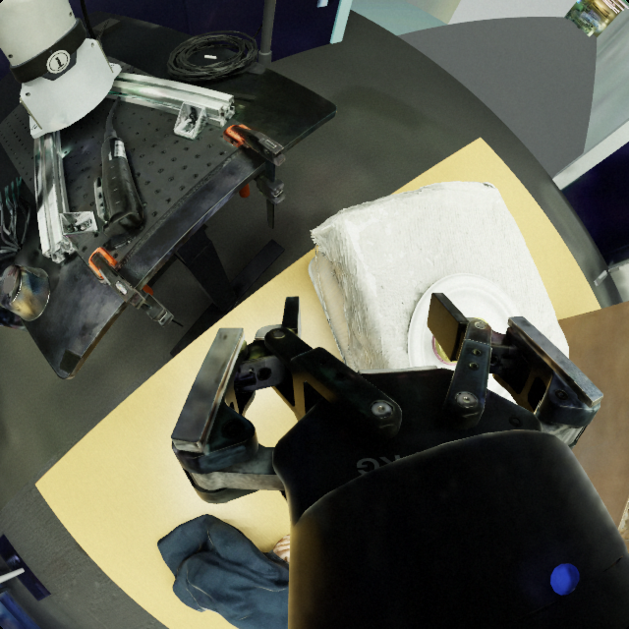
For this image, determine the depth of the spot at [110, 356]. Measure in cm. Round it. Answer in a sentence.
The spot at [110, 356] appears at a camera distance of 106cm.
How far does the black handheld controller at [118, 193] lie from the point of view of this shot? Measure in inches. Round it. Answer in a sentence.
Along the camera's viewing axis, the black handheld controller at [118, 193] is 12in out.
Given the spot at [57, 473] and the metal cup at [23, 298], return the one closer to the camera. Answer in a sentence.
Looking at the spot at [57, 473] and the metal cup at [23, 298], what sits nearer the lens is the metal cup at [23, 298].
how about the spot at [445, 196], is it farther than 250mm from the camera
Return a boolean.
True
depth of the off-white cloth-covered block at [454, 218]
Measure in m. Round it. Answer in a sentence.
The distance between the lens and the off-white cloth-covered block at [454, 218] is 0.35m.
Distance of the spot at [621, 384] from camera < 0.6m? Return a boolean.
True
